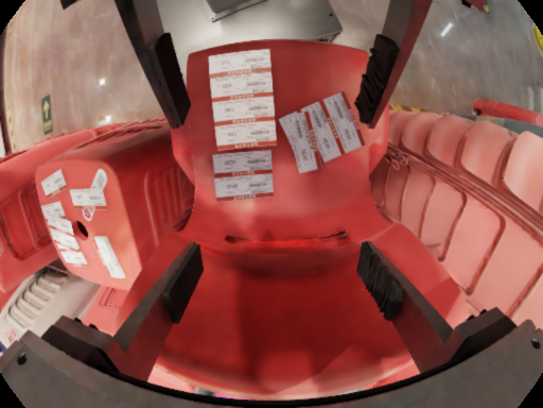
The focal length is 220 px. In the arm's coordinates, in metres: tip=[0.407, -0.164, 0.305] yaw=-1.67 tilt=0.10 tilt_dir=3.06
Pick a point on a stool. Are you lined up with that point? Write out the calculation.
Stool: pixel (123, 221)
Going straight down, the gripper lands at: (274, 166)
Error right in the image ~ -0.246 m
Error up in the image ~ -0.064 m
Image right, in the arm's axes = (cos(yaw), sin(yaw)) = (cos(-1.67), sin(-1.67)) = (-0.099, -0.995)
Image up, in the arm's axes = (-sin(yaw), cos(yaw)) = (0.995, -0.099)
Move = error right * image right + error up * image up = -0.246 * (-0.099, -0.995) + (-0.064) * (0.995, -0.099) = (-0.039, 0.251) m
Goal = tip + move = (0.407, -0.164) + (-0.039, 0.251) = (0.368, 0.087) m
Length of the move = sqrt((-0.039)**2 + 0.251**2) = 0.254 m
Lined up (within 0.02 m)? 0.254 >= 0.02, so no
